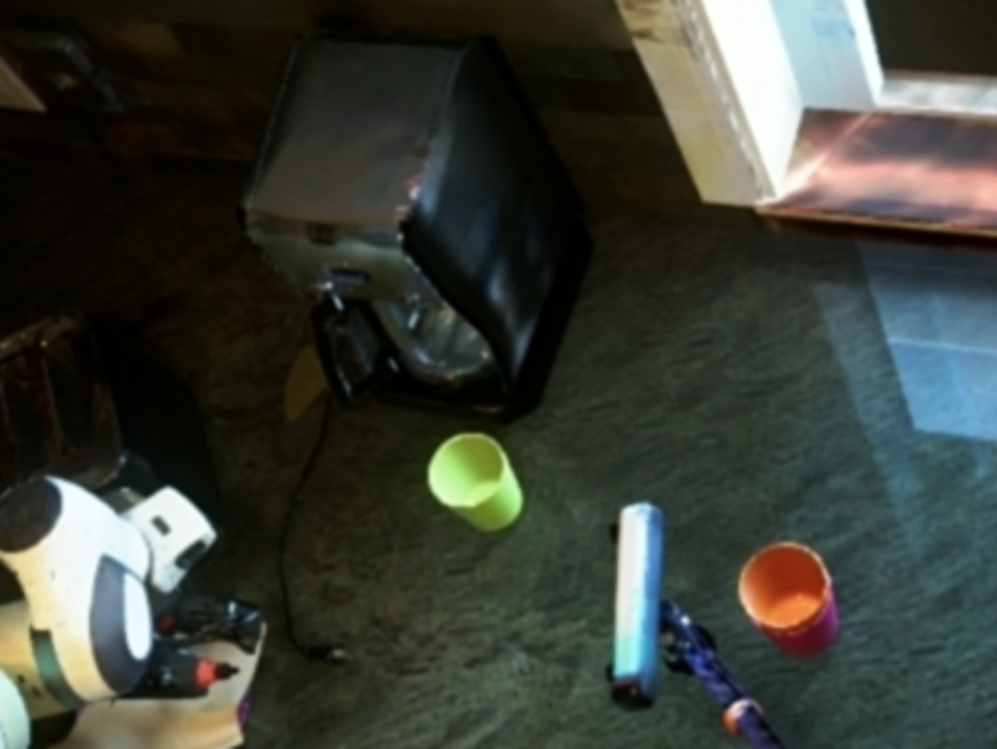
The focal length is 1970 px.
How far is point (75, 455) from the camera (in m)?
1.86
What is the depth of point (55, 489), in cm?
154.8
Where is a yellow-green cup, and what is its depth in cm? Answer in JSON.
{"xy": [467, 487], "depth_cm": 191.6}
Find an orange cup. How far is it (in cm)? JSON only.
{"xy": [784, 589], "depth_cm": 175.5}
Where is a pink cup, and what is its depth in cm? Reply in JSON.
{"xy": [817, 643], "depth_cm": 172.1}
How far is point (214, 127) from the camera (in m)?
2.08
